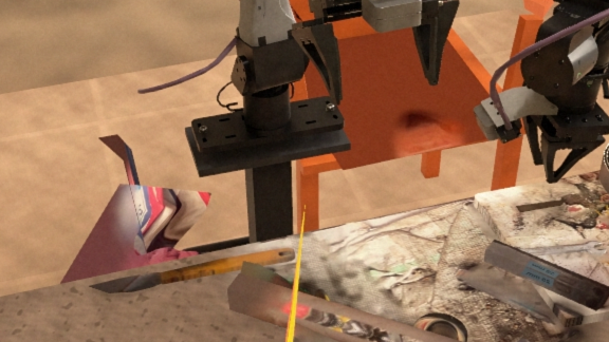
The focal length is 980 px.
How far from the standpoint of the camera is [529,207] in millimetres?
1224

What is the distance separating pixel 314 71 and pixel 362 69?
0.108m

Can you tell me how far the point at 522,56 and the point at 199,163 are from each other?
50.5 centimetres

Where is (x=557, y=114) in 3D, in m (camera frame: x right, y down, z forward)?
(0.276, -0.062, 1.092)

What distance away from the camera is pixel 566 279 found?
1099mm

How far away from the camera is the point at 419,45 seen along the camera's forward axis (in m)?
0.945

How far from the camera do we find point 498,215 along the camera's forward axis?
1.215 meters

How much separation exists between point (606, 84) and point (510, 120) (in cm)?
13.1

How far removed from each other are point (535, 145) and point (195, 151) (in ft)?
1.460

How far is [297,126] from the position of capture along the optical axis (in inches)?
51.50

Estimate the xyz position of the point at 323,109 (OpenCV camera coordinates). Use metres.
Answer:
(0.025, -0.084, 1.338)

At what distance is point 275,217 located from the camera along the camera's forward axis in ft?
4.610

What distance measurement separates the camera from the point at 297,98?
192.9 cm

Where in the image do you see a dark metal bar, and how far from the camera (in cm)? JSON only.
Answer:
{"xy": [504, 253], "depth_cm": 113.2}

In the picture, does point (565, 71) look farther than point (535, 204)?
No

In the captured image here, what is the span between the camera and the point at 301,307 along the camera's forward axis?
104.7cm

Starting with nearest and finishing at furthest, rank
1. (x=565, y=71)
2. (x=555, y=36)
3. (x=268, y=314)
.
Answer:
(x=555, y=36) → (x=565, y=71) → (x=268, y=314)

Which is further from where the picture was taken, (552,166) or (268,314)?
(552,166)
